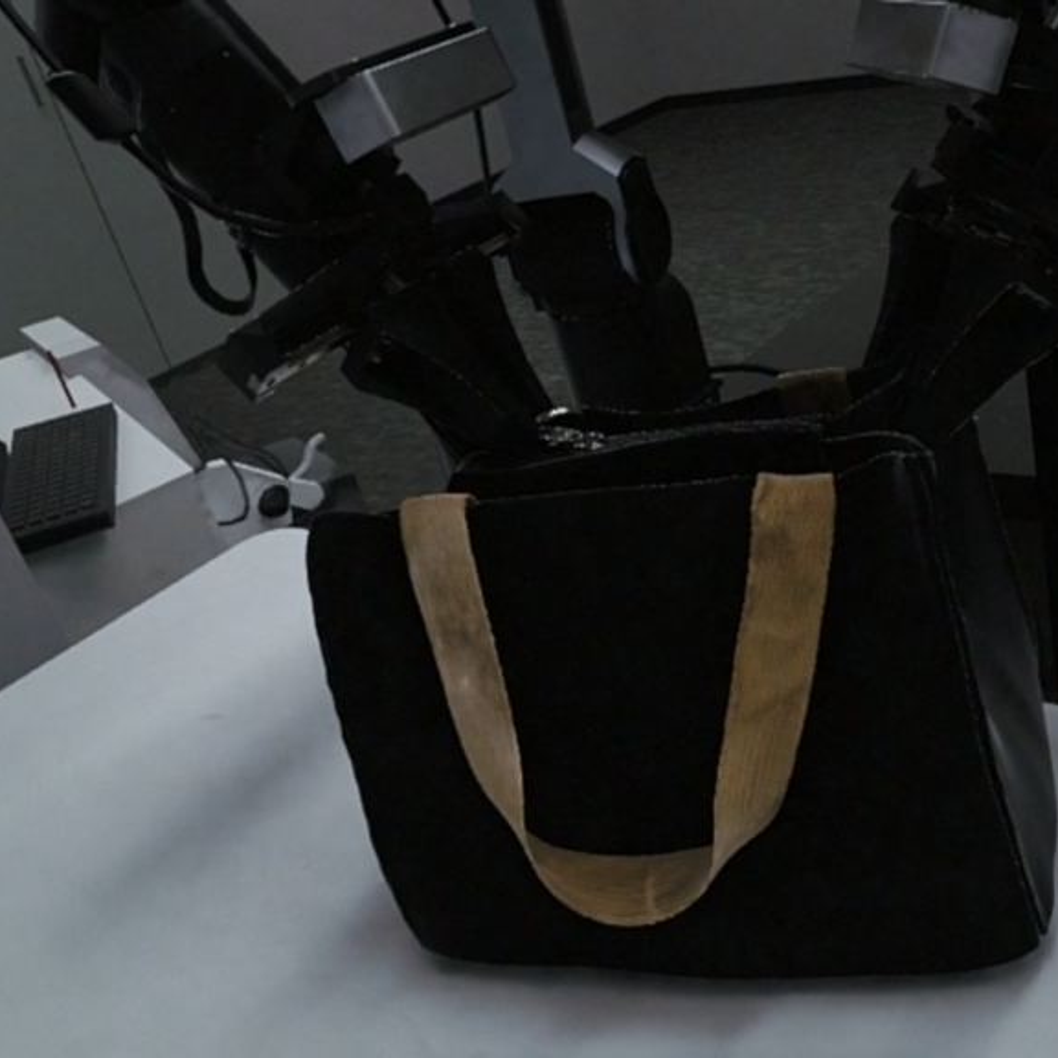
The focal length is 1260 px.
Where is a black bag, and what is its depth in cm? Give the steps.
Location: (553, 752)
Edges: (347, 751), (1035, 633)
Span in pixels = √((1035 - 347)² + (751 - 633)²) = 698 px
Real span ≈ 27.8 cm
Depth = focal length × real span / span in pixels = 1260 × 27.8 / 698 = 50.2 cm
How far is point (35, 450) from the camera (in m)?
1.521
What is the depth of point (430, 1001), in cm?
48.9
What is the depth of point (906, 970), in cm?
44.2
